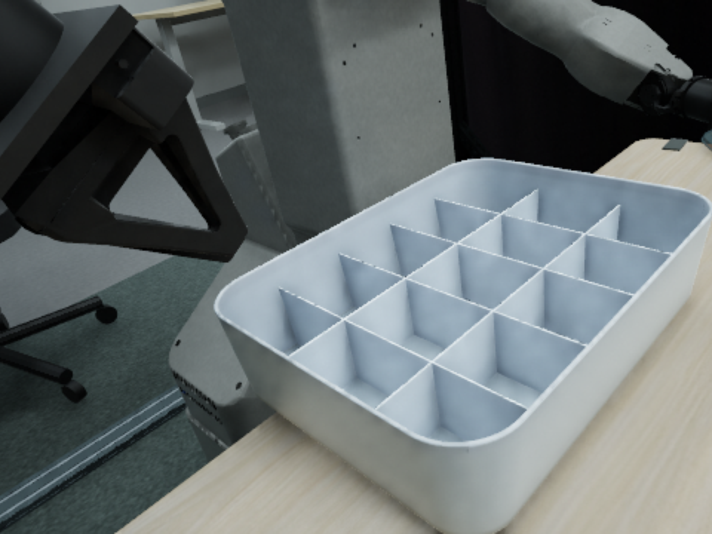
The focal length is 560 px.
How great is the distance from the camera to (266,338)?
43.1cm

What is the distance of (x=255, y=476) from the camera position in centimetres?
35.1

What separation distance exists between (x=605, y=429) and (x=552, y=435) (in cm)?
7.0

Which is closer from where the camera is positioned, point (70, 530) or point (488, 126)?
point (70, 530)

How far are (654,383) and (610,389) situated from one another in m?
0.043

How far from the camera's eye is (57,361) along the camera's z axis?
1.649 m

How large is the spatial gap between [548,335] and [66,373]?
1397 millimetres

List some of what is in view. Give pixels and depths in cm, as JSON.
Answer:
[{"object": "divided plastic box", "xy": [398, 303], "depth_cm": 41.0}]

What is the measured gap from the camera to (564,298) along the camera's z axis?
384 millimetres

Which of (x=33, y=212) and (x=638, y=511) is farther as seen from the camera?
(x=638, y=511)

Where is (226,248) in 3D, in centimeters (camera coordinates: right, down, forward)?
(-5.6, -0.8, 24.7)

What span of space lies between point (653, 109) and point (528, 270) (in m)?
0.613

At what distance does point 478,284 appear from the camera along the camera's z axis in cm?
44.3

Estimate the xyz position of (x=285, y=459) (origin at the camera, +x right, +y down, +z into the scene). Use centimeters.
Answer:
(-4.4, 12.2, 35.9)

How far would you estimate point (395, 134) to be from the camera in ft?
2.043

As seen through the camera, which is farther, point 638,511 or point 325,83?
point 325,83

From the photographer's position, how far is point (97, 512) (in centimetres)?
113.8

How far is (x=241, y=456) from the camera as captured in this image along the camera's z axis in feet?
1.210
